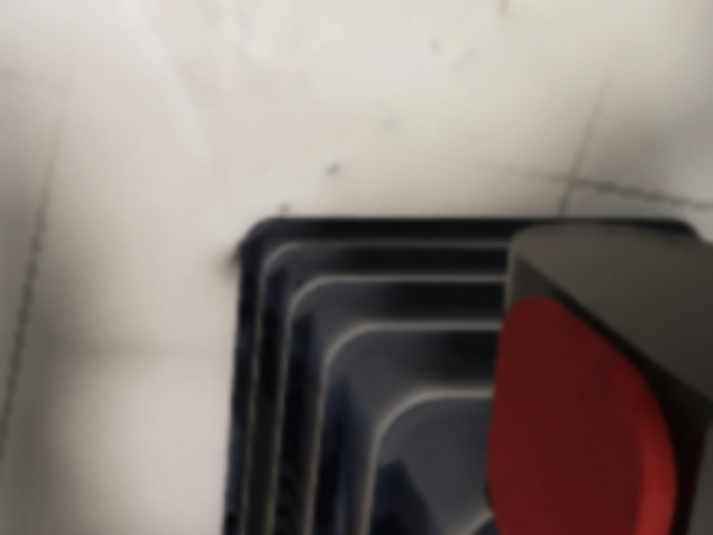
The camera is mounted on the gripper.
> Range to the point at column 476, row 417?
Depth: 389 millimeters.
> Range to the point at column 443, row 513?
Depth: 347 millimeters.
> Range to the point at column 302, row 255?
Depth: 577 millimeters.
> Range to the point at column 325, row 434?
Depth: 457 millimeters.
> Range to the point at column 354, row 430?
Depth: 434 millimeters.
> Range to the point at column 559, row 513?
Depth: 94 millimeters.
